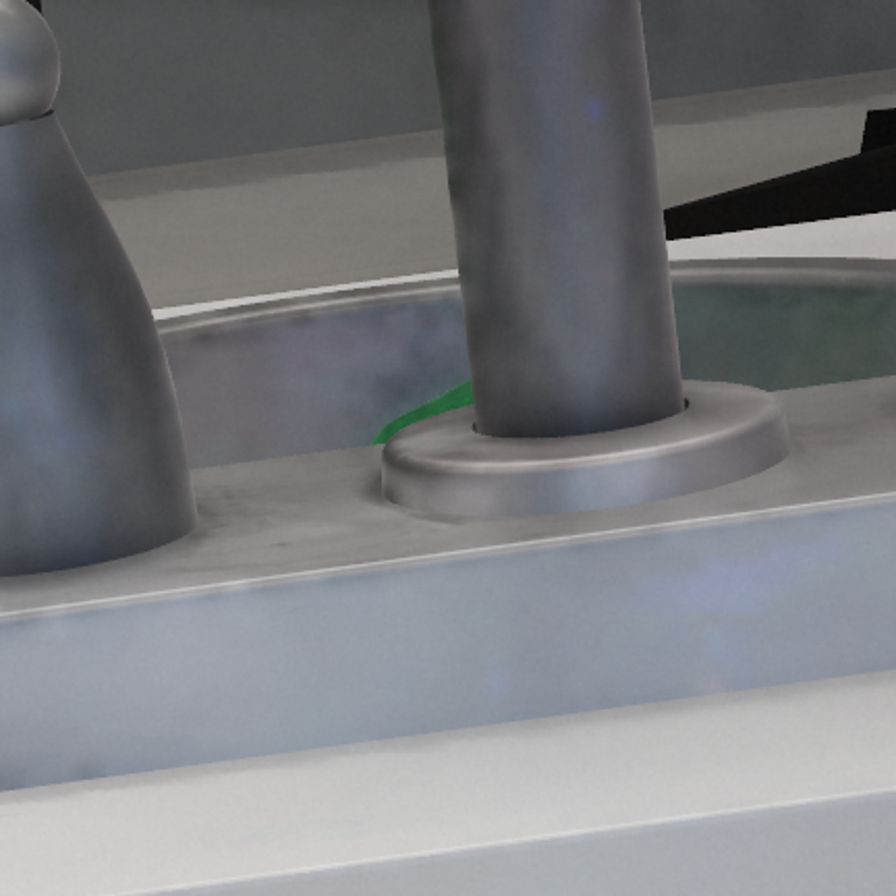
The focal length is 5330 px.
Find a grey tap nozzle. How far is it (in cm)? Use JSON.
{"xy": [529, 108], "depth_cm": 48.2}
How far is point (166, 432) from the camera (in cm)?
48.8
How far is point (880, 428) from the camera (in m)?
0.499
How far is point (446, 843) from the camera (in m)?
0.433
